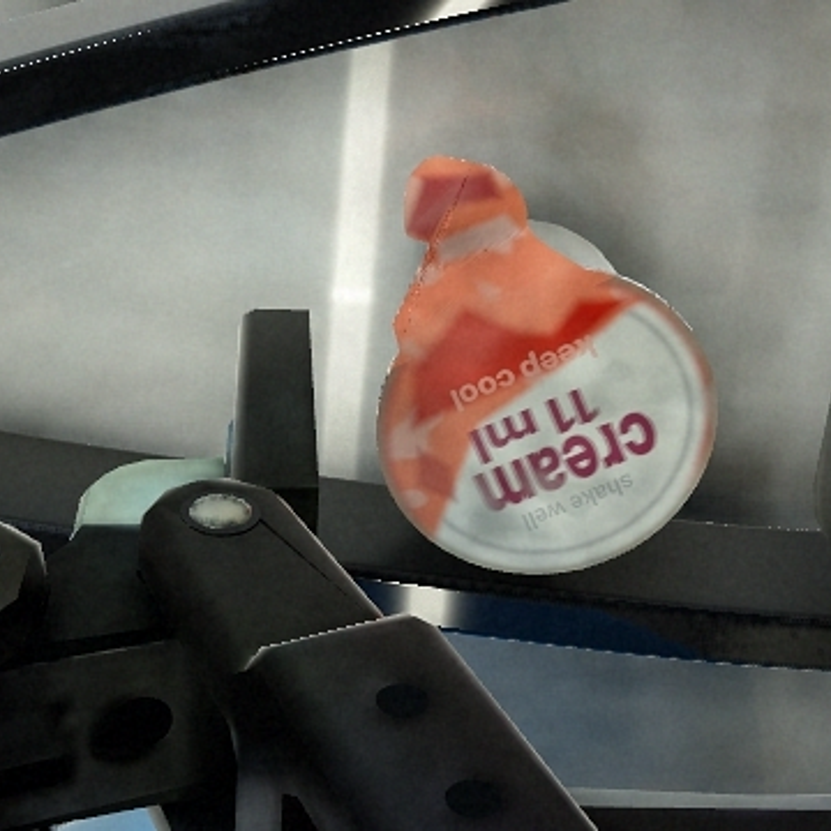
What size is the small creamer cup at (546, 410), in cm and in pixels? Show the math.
Physical size ≈ 3.8 cm
Edges: (526, 574), (570, 231)
Size in the image = √((570 - 526)² + (574 - 231)²) = 346 px
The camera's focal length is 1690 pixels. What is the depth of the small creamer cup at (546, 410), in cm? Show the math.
Distance = focal length × physical size / size in the image = 1690 × 3.8 / 346 = 18.6 cm
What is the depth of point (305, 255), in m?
0.193
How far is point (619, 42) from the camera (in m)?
0.183
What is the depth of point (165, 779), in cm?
12.4
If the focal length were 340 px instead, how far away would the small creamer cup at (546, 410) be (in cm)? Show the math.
Distance = focal length × physical size / size in the image = 340 × 3.8 / 346 = 3.7 cm
